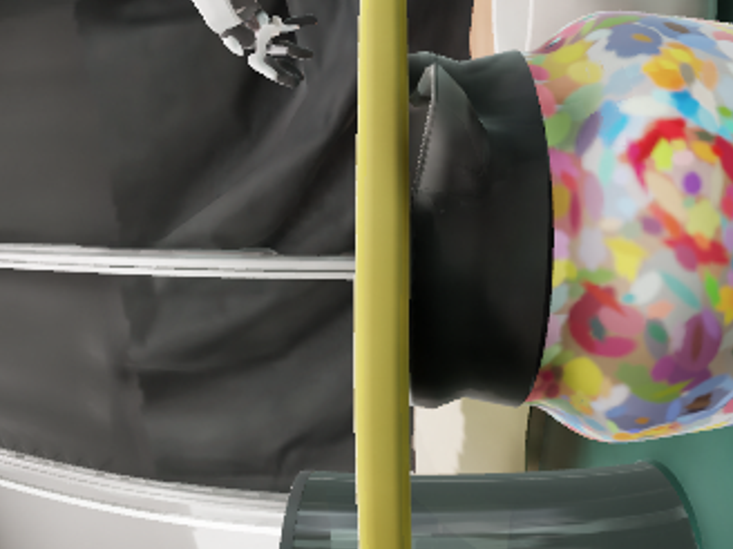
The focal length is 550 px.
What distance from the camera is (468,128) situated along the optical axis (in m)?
0.087

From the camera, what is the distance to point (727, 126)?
0.084m

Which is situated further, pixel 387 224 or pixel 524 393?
pixel 524 393

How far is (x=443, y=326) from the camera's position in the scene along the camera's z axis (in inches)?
4.04

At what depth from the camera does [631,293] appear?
92mm

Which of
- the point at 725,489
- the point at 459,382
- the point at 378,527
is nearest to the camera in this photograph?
the point at 378,527

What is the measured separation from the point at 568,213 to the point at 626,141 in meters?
0.017

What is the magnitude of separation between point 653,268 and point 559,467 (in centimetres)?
40.7

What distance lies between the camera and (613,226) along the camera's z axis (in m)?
0.092

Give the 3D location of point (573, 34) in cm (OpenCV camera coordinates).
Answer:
(4.8, -5.5, 11.3)

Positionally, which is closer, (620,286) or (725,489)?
(620,286)

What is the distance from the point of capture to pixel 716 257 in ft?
0.274

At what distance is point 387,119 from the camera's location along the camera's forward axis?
0.096 m

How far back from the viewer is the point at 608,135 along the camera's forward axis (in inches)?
3.66

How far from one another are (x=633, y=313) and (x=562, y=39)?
67mm

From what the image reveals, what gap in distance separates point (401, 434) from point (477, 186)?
4.6 cm

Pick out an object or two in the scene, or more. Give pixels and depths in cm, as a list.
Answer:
- floral pot [655,179]: 8.6 cm
- yellow adjustable wrench [392,273]: 9.4 cm

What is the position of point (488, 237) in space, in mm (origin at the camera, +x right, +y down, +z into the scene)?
(22, -7, 100)
